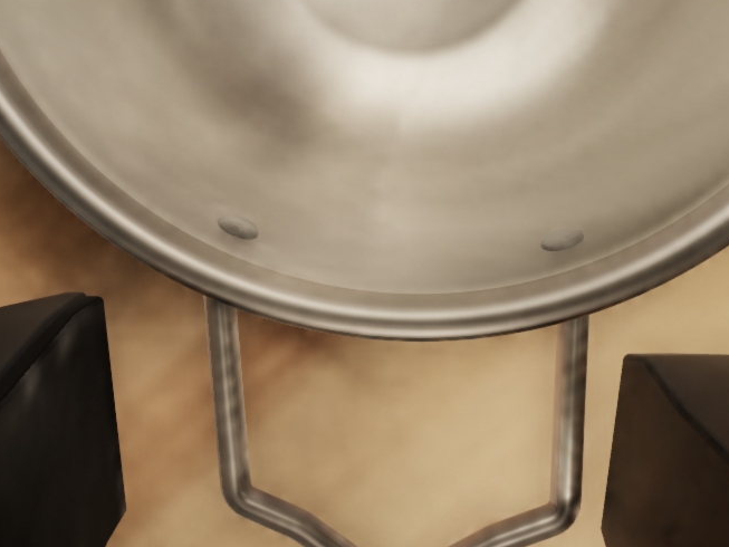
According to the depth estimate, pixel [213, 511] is 10.7 cm from the camera.
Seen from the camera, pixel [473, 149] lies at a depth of 9.7 cm.
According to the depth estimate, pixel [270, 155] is 9.4 cm from the camera.
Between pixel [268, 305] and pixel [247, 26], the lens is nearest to pixel [268, 305].
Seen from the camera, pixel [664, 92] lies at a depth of 9.0 cm.
